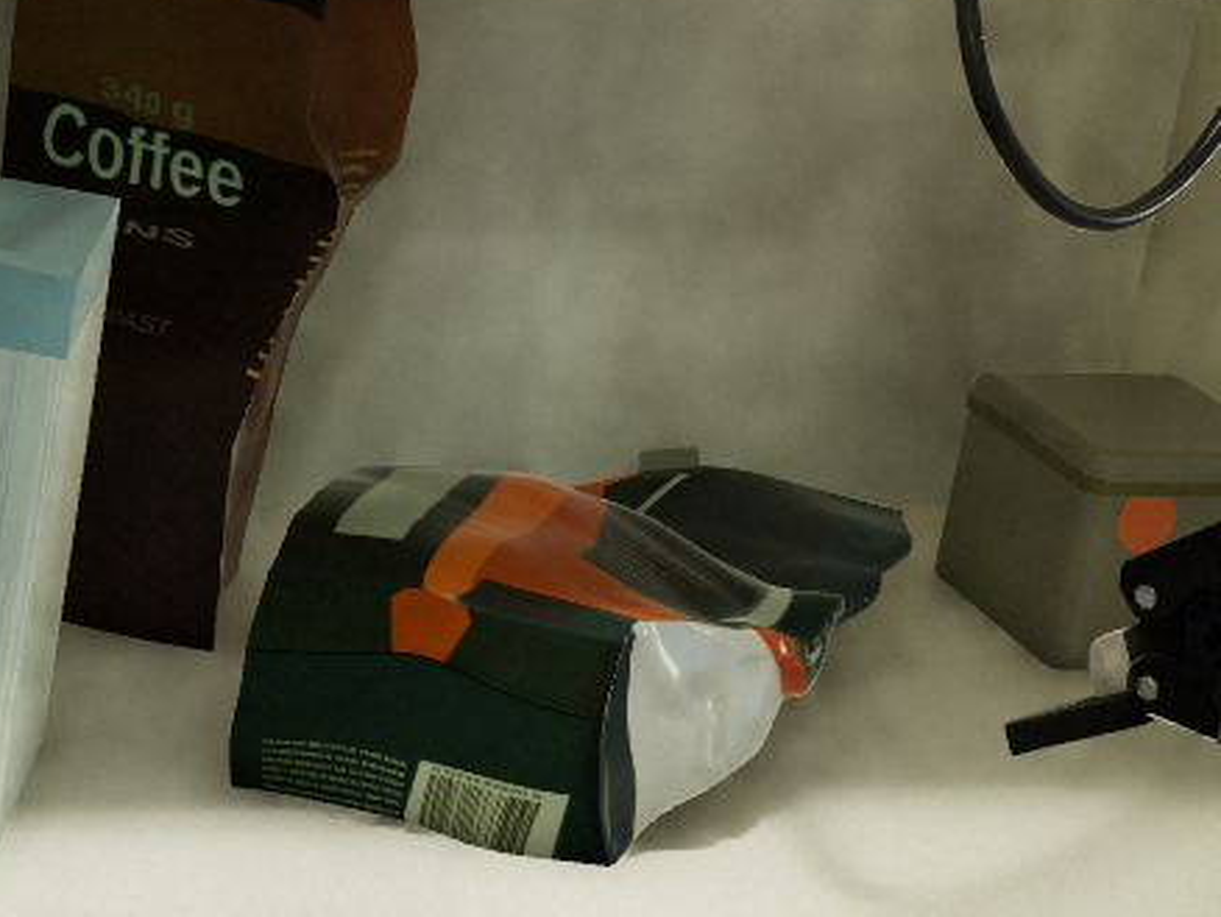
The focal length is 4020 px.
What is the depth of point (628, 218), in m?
1.110
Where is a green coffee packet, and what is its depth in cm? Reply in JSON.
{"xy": [564, 659], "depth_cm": 89.7}
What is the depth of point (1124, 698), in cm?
79.2
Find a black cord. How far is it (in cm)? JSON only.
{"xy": [1007, 143], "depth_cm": 80.7}
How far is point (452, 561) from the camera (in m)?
0.906
